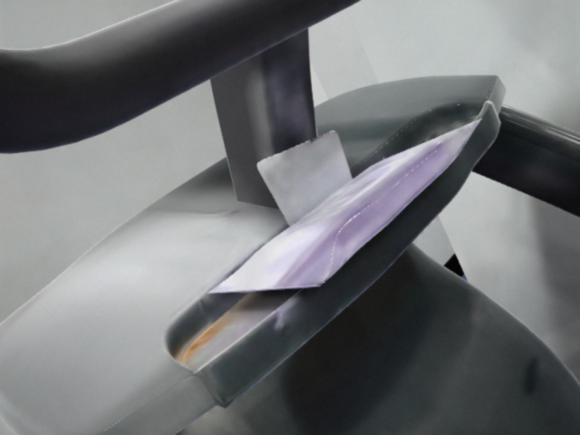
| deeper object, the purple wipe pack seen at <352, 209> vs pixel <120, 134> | Pixel <120, 134>. |
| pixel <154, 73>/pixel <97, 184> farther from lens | Pixel <97, 184>. |
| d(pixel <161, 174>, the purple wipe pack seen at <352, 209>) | 1.10 m. |
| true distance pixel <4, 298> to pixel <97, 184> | 0.32 m. |
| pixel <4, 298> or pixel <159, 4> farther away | Pixel <159, 4>. |
